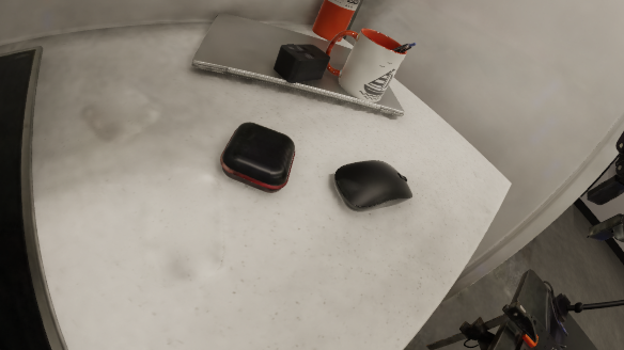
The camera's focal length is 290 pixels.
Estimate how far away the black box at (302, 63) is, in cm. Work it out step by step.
Physical size ~ 8.3 cm
Edge pixels: (274, 63), (328, 63)
Apparent size = 328 - 274 = 54 px
Depth = focal length * physical size / apparent size = 290 * 8.3 / 54 = 44.6 cm
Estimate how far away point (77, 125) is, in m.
0.236
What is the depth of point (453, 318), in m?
1.183
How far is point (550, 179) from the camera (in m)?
0.520
